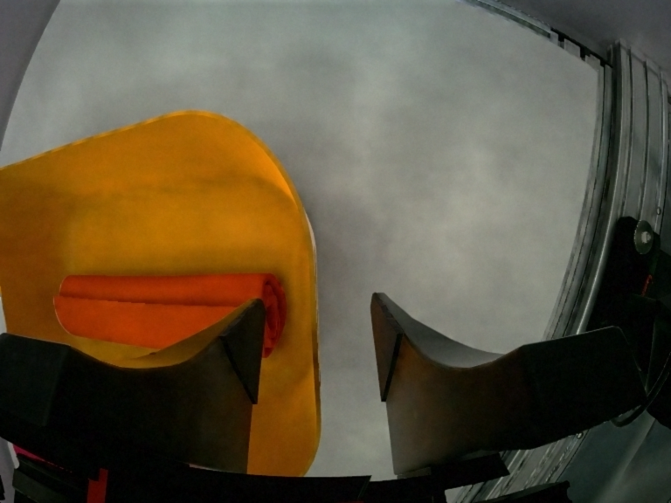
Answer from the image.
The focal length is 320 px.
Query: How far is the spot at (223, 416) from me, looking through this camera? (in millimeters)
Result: 89
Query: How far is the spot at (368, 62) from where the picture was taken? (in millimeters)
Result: 238
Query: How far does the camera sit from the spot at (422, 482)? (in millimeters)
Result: 62
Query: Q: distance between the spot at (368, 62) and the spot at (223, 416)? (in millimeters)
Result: 264
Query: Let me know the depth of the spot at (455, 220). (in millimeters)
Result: 243
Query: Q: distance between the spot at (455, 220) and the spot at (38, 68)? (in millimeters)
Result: 555
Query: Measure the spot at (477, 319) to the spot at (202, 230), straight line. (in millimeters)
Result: 240
